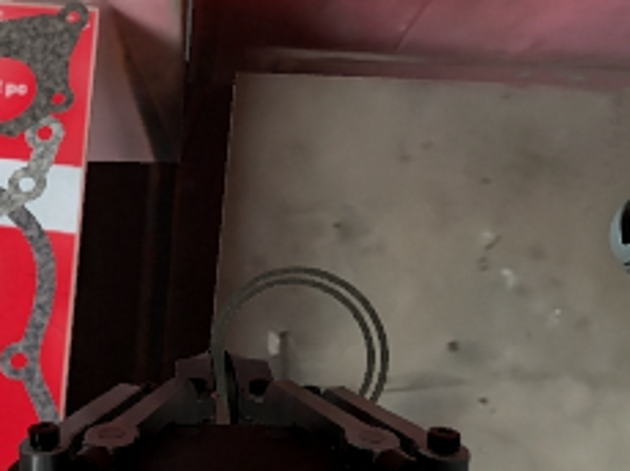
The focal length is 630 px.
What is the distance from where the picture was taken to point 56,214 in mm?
246

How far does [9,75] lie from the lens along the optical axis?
0.836 feet

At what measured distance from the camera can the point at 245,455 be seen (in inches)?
4.93

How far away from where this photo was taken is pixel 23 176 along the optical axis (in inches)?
9.65

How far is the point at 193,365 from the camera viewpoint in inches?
7.31

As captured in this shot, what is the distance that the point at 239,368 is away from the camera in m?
0.19
